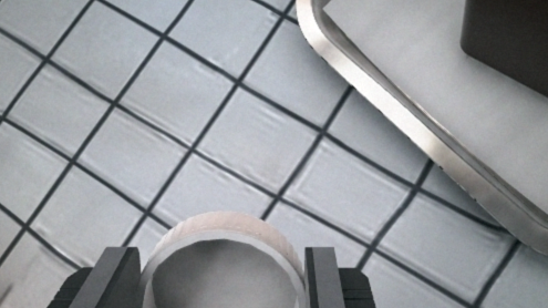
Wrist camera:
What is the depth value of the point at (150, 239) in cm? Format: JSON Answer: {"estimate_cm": 31.5}
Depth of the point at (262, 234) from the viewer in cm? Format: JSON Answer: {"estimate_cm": 16.1}
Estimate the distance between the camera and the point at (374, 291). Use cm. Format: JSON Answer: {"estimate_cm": 28.6}
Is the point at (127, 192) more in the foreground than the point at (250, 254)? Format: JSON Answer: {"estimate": false}
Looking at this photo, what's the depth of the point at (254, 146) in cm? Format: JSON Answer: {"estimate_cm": 31.7}
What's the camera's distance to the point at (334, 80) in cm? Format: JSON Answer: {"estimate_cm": 31.8}
